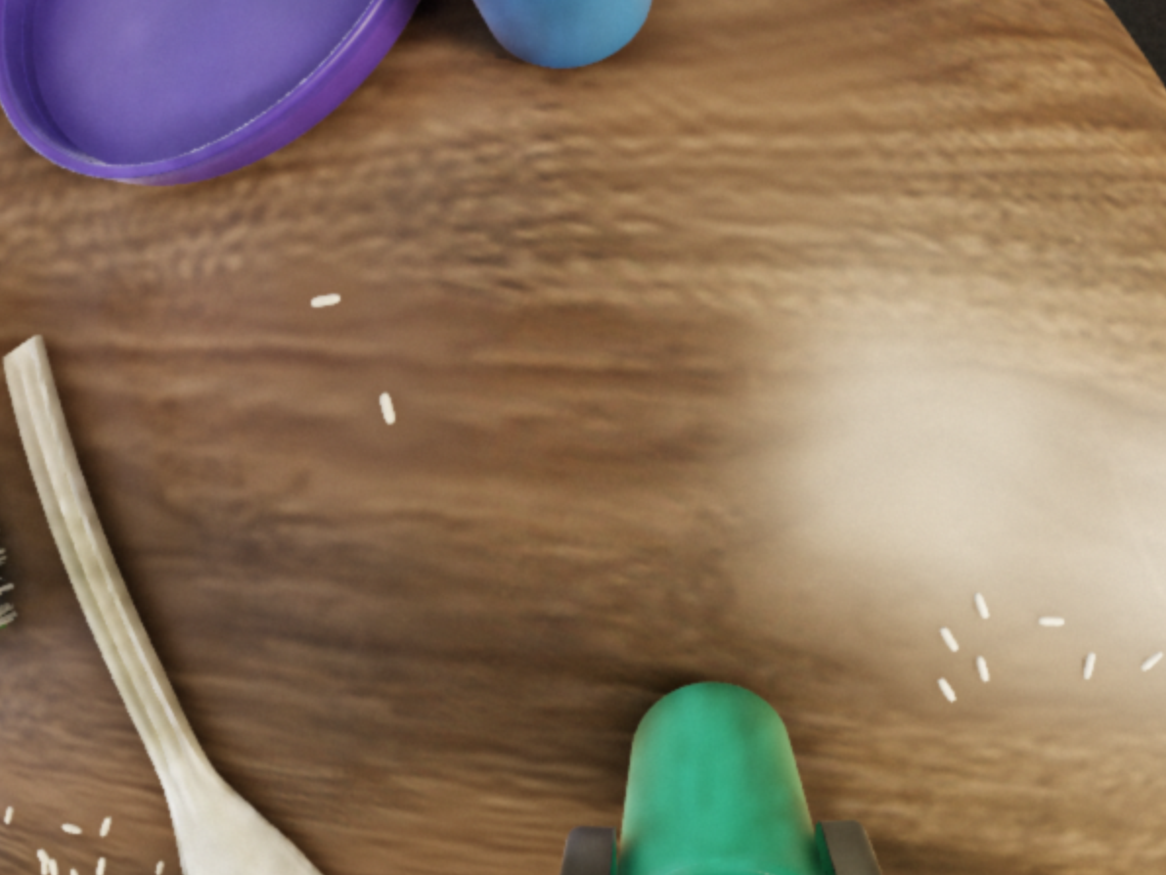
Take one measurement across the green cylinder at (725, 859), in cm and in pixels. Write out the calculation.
Real span ≈ 2.6 cm
Endpoints: (618, 859), (819, 859)
Span in pixels = 819 - 618 = 201 px
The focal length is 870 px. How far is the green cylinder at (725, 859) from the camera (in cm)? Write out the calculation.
Distance from the camera = focal length · real span / span in pixels = 870 · 2.6 / 201 = 11.3 cm
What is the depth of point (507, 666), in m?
0.155
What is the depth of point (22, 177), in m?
0.132
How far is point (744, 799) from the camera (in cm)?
11.2
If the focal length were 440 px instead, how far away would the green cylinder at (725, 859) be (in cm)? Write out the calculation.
Distance from the camera = focal length · real span / span in pixels = 440 · 2.6 / 201 = 5.7 cm
